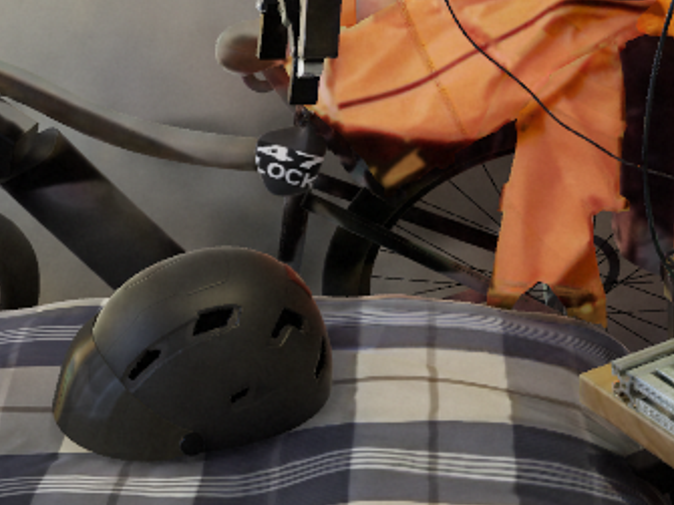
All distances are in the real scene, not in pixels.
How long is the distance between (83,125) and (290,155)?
0.301 metres

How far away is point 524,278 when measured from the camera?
235.9 cm

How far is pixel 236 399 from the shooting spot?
1.828m

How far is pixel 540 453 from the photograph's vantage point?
1820 mm

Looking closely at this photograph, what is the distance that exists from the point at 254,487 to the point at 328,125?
2.579 feet

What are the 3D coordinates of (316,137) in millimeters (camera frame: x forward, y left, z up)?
(2472, 27, 155)

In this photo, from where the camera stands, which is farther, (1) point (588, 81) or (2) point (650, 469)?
(1) point (588, 81)

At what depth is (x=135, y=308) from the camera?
183.1 centimetres

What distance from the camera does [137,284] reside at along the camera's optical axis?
1.858 metres

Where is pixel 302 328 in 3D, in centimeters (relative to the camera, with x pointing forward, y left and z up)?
(185.8, 3.5, -7.7)

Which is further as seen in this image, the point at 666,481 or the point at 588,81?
the point at 588,81

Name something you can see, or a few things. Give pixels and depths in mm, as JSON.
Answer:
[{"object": "black helmet", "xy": [157, 345], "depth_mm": 1814}]

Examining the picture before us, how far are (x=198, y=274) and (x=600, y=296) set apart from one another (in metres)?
0.723

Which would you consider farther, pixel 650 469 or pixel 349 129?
pixel 349 129

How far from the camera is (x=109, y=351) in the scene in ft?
6.042

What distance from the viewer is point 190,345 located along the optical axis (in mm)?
1810

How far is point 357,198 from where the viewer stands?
8.615 ft

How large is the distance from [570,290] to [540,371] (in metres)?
0.402
